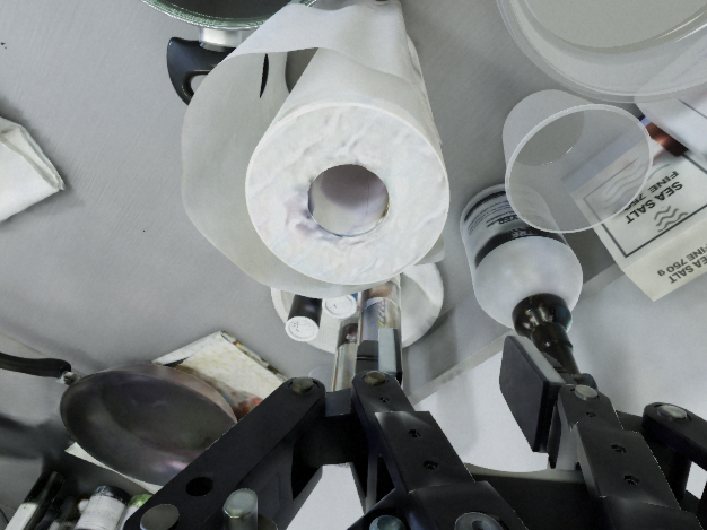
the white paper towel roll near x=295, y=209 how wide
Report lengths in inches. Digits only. 5.4
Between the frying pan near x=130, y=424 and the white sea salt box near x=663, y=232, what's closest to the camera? white sea salt box
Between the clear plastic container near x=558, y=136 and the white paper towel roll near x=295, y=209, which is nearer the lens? white paper towel roll
